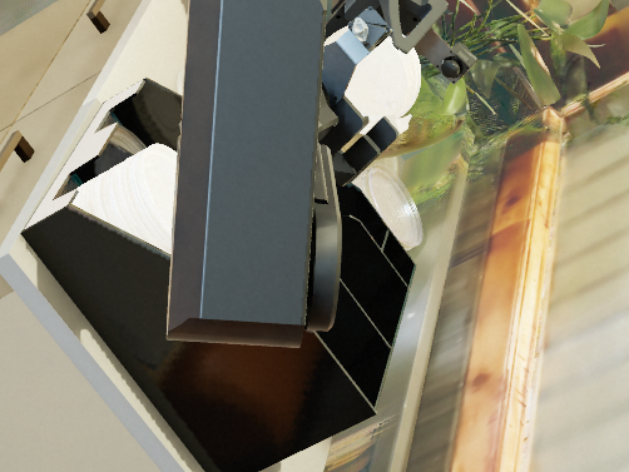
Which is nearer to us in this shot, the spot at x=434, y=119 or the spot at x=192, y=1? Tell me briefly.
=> Closer: the spot at x=192, y=1
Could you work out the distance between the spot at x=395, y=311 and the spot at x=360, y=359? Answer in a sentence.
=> They're about 0.07 m apart.
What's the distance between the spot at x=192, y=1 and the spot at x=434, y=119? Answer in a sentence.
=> My estimate is 0.91 m.
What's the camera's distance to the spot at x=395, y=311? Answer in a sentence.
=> The camera is 1.83 m from the spot at x=395, y=311.
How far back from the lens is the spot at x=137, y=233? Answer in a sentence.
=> It's 1.68 m away.
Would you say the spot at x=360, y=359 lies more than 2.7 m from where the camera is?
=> no
